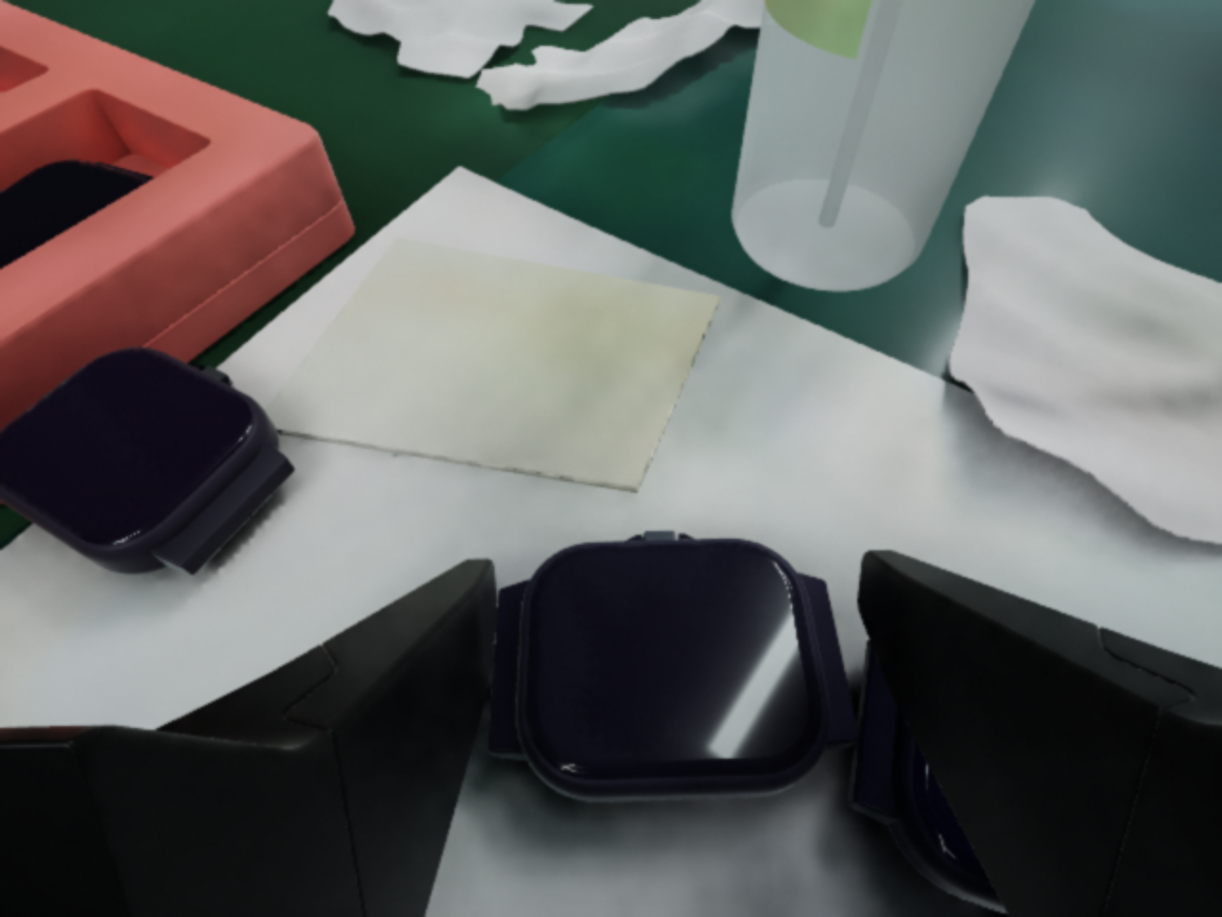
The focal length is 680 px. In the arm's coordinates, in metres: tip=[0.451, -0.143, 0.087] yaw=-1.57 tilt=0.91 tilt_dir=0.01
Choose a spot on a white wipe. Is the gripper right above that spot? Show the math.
White wipe: pixel (642, 48)
Spot straight below the gripper: (672, 616)
Gap right in the image: about 0.005 m, ignoring height (the point only appears left of the landing spot because of the viewpoint)
Gap up in the image: about 0.237 m
Image right, in the arm's axes = (cos(yaw), sin(yaw)) = (cos(-1.57), sin(-1.57)) = (0.001, -1.000)
Image up, in the arm's axes = (-sin(yaw), cos(yaw)) = (1.000, 0.001)
Move = gap right * image right + gap up * image up = 0.005 * (0.001, -1.000) + 0.237 * (1.000, 0.001) = (0.237, -0.005) m
Goal = tip + move = (0.451, -0.143) + (0.237, -0.005) = (0.688, -0.148) m
Distance to move = sqrt(0.237^2 + (-0.005)^2) = 0.237 m
Lined up (within 0.02 m)? 0.237 >= 0.02, so no
